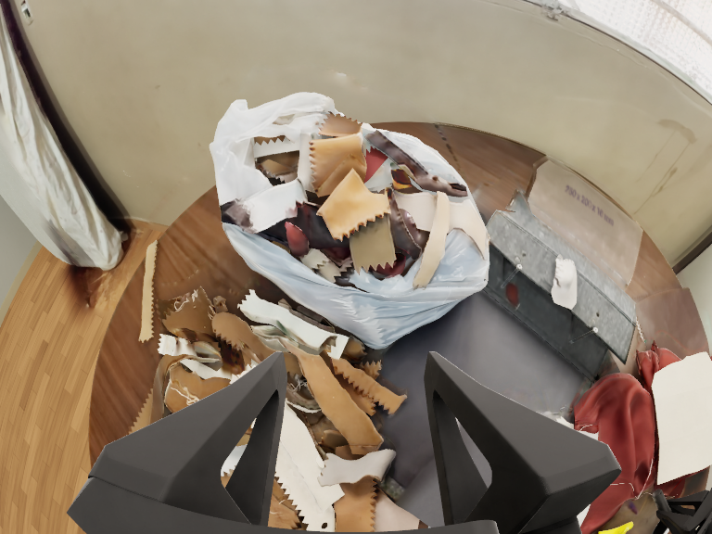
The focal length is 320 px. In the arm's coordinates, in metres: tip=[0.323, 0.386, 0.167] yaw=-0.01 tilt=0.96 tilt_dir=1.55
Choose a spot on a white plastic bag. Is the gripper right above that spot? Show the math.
White plastic bag: pixel (459, 272)
Going straight down, the gripper lands at: (353, 412)
Error right in the picture ≈ 0.106 m
Error up in the picture ≈ 0.126 m
Picture right, in the arm's axes = (cos(yaw), sin(yaw)) = (cos(-0.01), sin(-0.01)) = (1.000, -0.010)
Picture up, in the arm's axes = (-sin(yaw), cos(yaw)) = (0.010, 1.000)
Move = error right × picture right + error up × picture up = 0.106 × (1.000, -0.010) + 0.126 × (0.010, 1.000) = (0.107, 0.125) m
Goal = tip + move = (0.323, 0.386) + (0.107, 0.125) = (0.430, 0.511) m
Distance to move = √(0.107² + 0.125²) = 0.165 m
Lined up (within 0.02 m)? 0.165 ≥ 0.02, so no
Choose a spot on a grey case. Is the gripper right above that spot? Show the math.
Grey case: pixel (529, 297)
Going straight down, the gripper lands at: (353, 412)
Error right in the picture ≈ 0.246 m
Error up in the picture ≈ 0.139 m
Picture right, in the arm's axes = (cos(yaw), sin(yaw)) = (cos(-0.01), sin(-0.01)) = (1.000, -0.010)
Picture up, in the arm's axes = (-sin(yaw), cos(yaw)) = (0.010, 1.000)
Move = error right × picture right + error up × picture up = 0.246 × (1.000, -0.010) + 0.139 × (0.010, 1.000) = (0.247, 0.137) m
Goal = tip + move = (0.323, 0.386) + (0.247, 0.137) = (0.570, 0.523) m
Distance to move = √(0.247² + 0.137²) = 0.282 m
Lined up (within 0.02 m)? 0.282 ≥ 0.02, so no
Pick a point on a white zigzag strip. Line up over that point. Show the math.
White zigzag strip: pixel (271, 316)
Going straight down, the gripper lands at: (353, 412)
Error right in the picture ≈ -0.098 m
Error up in the picture ≈ 0.111 m
Picture right, in the arm's axes = (cos(yaw), sin(yaw)) = (cos(-0.01), sin(-0.01)) = (1.000, -0.010)
Picture up, in the arm's axes = (-sin(yaw), cos(yaw)) = (0.010, 1.000)
Move = error right × picture right + error up × picture up = -0.098 × (1.000, -0.010) + 0.111 × (0.010, 1.000) = (-0.097, 0.112) m
Goal = tip + move = (0.323, 0.386) + (-0.097, 0.112) = (0.226, 0.498) m
Distance to move = √((-0.097)² + 0.112²) = 0.148 m
Already lined up (within 0.02 m)? 0.148 ≥ 0.02, so no
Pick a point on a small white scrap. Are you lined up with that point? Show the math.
Small white scrap: pixel (563, 278)
Going straight down, the gripper lands at: (353, 412)
Error right in the picture ≈ 0.257 m
Error up in the picture ≈ 0.131 m
Picture right, in the arm's axes = (cos(yaw), sin(yaw)) = (cos(-0.01), sin(-0.01)) = (1.000, -0.010)
Picture up, in the arm's axes = (-sin(yaw), cos(yaw)) = (0.010, 1.000)
Move = error right × picture right + error up × picture up = 0.257 × (1.000, -0.010) + 0.131 × (0.010, 1.000) = (0.258, 0.128) m
Goal = tip + move = (0.323, 0.386) + (0.258, 0.128) = (0.581, 0.514) m
Distance to move = √(0.258² + 0.128²) = 0.288 m
Lined up (within 0.02 m)? 0.288 ≥ 0.02, so no
